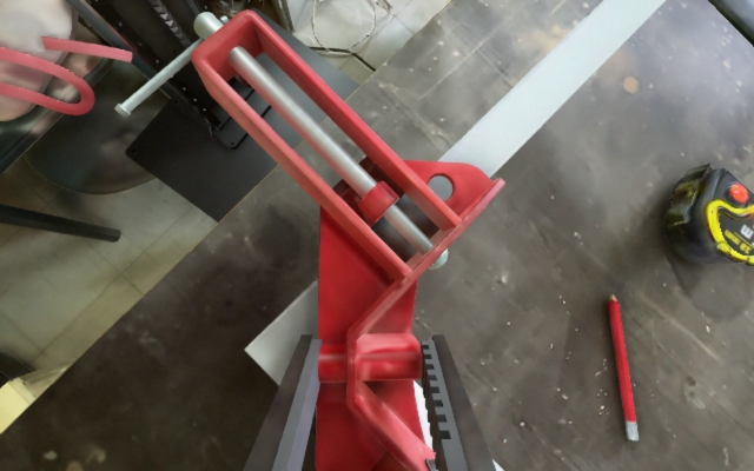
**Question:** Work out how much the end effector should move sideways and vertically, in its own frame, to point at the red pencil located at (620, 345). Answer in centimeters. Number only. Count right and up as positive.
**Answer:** [+18.6, -8.9]

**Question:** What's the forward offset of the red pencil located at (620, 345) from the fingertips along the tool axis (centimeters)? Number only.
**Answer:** 11.7

